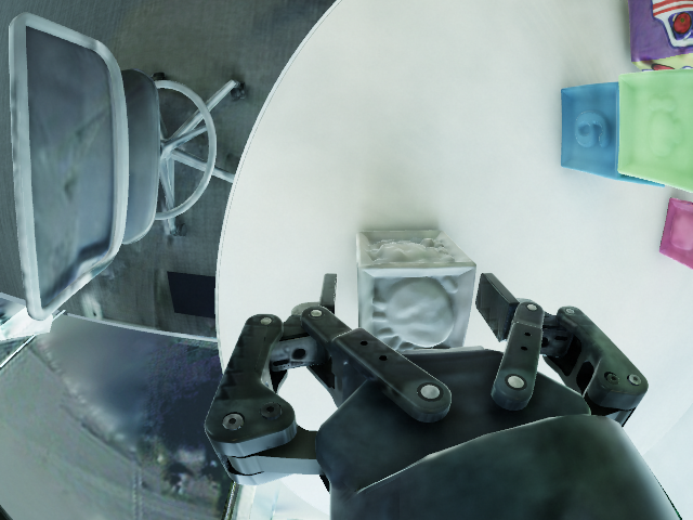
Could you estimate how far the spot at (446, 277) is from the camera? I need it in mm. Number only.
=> 138
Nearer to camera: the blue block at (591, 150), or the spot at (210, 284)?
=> blue block at (591, 150)
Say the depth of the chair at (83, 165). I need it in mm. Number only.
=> 345
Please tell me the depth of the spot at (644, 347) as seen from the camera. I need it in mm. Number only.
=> 232
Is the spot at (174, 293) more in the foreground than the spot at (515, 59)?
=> no
